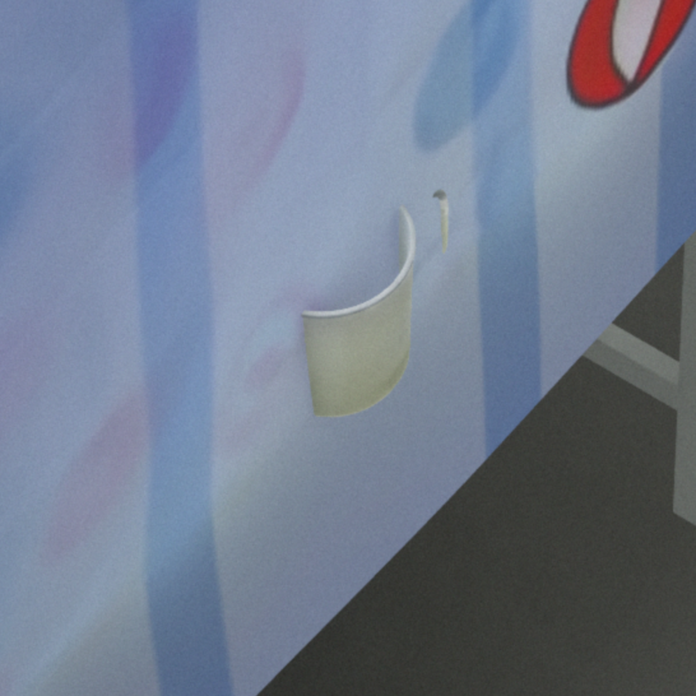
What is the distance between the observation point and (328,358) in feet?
6.652

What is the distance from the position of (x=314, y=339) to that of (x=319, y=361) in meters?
0.021

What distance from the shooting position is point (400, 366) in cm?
207.7

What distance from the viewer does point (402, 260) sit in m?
2.061

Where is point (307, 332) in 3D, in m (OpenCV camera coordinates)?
(-0.021, -0.008, 2.008)

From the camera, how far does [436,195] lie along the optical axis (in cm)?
206.7

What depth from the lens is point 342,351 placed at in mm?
2023

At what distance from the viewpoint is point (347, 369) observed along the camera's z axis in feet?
6.687

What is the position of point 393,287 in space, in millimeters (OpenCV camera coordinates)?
(24, -32, 2001)

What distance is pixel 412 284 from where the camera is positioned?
2.046 meters

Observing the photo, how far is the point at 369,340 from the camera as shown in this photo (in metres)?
2.024

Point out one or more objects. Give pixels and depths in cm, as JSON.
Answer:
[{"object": "white mug", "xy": [339, 353], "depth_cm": 202.4}]

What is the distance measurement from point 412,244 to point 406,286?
0.075ft

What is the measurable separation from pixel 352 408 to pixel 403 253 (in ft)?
0.300
